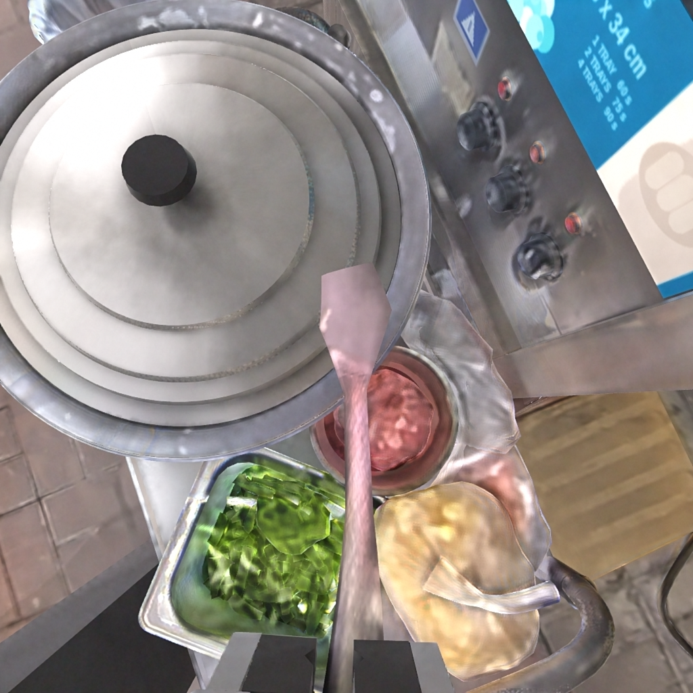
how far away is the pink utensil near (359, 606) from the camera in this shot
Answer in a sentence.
The photo places the pink utensil near (359, 606) at a depth of 7.9 centimetres.
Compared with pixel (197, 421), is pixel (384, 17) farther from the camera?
Yes.
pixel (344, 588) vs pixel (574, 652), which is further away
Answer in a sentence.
Given pixel (344, 588) and pixel (574, 652), the farther one from the lens is pixel (574, 652).
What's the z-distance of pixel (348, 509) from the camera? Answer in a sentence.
From the viewpoint of this photo, pixel (348, 509) is 9.5 centimetres away.
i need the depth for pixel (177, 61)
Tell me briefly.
The range from the camera to pixel (177, 61) is 27.7 centimetres.
